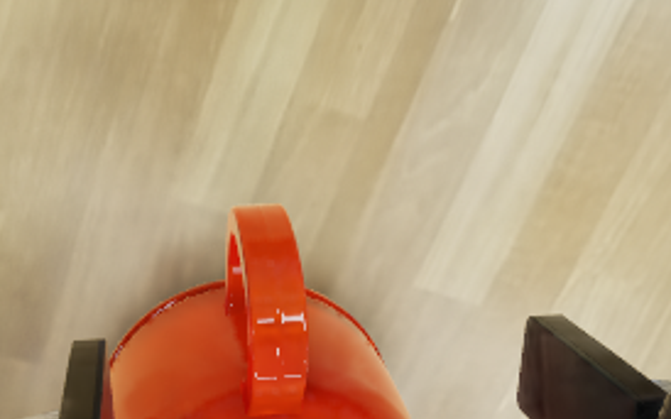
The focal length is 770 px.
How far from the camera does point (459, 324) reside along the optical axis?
0.983ft

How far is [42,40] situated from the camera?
0.783 ft

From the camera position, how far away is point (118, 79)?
0.248 m

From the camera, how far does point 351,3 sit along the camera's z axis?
0.854ft

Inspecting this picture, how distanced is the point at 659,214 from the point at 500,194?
5.9 cm

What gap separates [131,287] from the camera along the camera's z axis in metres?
0.266

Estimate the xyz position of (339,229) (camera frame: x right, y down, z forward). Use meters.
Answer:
(0.000, 0.007, 0.279)

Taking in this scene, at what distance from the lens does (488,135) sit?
28.3 cm

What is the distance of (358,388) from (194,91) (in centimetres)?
11.0

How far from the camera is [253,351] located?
0.187 metres

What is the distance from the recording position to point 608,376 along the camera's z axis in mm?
141

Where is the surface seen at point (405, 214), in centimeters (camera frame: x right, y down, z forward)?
(2.3, 0.2, 28.3)

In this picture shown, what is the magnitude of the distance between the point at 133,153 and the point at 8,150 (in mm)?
42

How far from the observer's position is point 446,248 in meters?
0.290

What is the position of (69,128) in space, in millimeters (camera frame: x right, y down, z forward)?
(-88, -27, 247)
